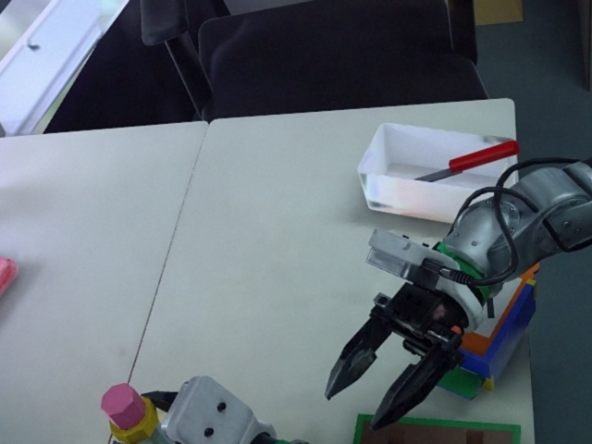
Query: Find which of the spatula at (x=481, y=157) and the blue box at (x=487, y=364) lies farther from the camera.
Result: the spatula
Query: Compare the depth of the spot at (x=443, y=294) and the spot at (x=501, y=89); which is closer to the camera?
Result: the spot at (x=443, y=294)
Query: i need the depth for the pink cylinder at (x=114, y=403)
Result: 62.8 centimetres
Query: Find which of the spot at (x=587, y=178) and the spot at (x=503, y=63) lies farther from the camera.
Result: the spot at (x=503, y=63)
